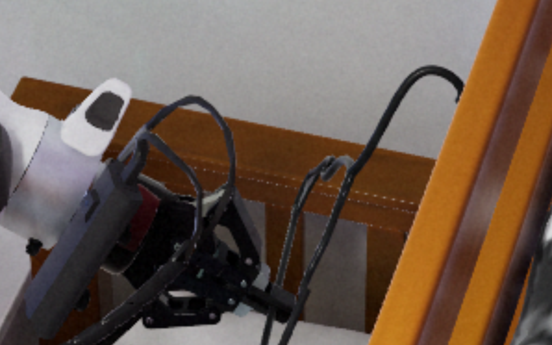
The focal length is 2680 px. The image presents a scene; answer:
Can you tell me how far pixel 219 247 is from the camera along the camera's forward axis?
1973 mm

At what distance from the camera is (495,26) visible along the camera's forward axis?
4.049 feet

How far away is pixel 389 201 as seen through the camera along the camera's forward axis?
241.2cm

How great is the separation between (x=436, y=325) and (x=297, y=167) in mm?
1307

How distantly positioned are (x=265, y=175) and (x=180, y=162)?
65.3 centimetres

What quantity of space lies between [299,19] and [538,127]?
117.6 centimetres

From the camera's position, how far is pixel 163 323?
1986 millimetres

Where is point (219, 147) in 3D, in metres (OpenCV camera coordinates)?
(-0.052, -0.023, 2.460)

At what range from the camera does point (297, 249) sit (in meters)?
2.532

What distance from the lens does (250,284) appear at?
1966 mm

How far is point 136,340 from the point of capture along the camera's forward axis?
2472mm

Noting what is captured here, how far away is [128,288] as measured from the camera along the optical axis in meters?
2.909

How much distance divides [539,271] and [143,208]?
619mm

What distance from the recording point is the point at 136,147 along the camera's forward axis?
184.0 cm

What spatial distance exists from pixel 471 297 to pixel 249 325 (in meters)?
1.194

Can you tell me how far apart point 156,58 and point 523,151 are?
4.254 feet

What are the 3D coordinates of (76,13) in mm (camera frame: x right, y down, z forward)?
(-197, -156, 2649)

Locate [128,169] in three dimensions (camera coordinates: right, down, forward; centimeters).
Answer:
(-10.2, -0.2, 184.9)
